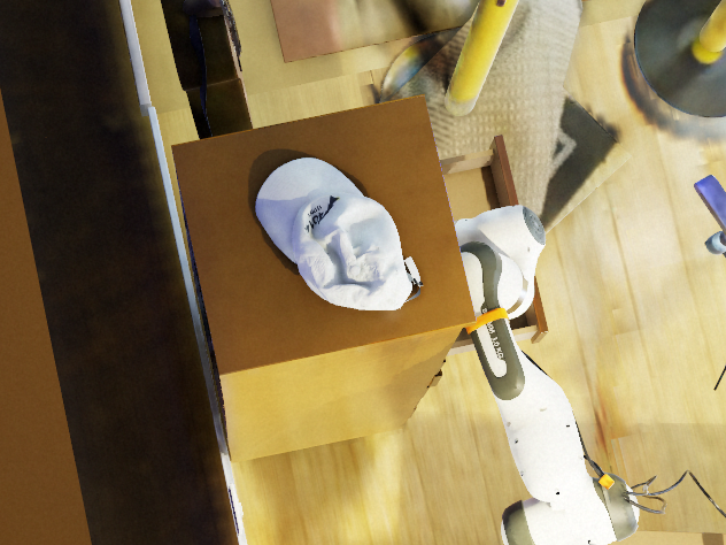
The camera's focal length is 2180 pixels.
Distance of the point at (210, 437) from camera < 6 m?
Yep

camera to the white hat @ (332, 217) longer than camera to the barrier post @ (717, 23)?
Nope

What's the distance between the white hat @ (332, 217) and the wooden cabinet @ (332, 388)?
0.57 m

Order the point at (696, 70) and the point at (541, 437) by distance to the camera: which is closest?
The point at (541, 437)

